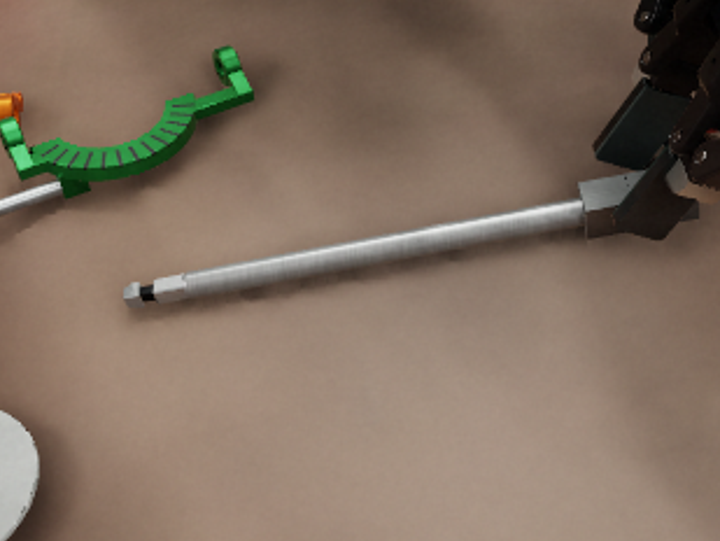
Which is nearest the camera out of the crank near [222, 280] and pixel [222, 122]?
Answer:
the crank near [222, 280]
Measured from the camera, is pixel [236, 24] farther than pixel [464, 406]? True or false?
Answer:
true
Estimate the distance that separates pixel [399, 413] and the crank near [222, 280].
Answer:
94 millimeters
What's the camera's distance to pixel [418, 390]?
Answer:
480 millimeters
Give the depth of pixel [399, 413] relative to the camera.
Answer:
475 millimeters
Please tell me the depth of pixel [168, 376] as seen from the camera.
Answer:
507 millimeters
What is the depth value of pixel [29, 229]?
Answer:
579 millimeters
